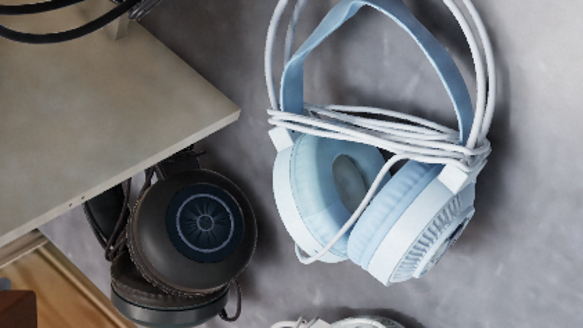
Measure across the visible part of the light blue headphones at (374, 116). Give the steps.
Physical size: about 16.0 cm
Endpoints: (271, 123), (494, 109)
Size in the image = sqrt((494 - 271)^2 + (123 - 109)^2) = 223 px
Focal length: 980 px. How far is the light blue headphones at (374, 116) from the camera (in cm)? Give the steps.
Distance = focal length * physical size / size in the image = 980 * 16.0 / 223 = 70.3 cm
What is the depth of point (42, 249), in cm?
120.2
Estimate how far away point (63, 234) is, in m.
1.109
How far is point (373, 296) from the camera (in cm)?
82.9
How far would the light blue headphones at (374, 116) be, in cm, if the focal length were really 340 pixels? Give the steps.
Distance = focal length * physical size / size in the image = 340 * 16.0 / 223 = 24.4 cm
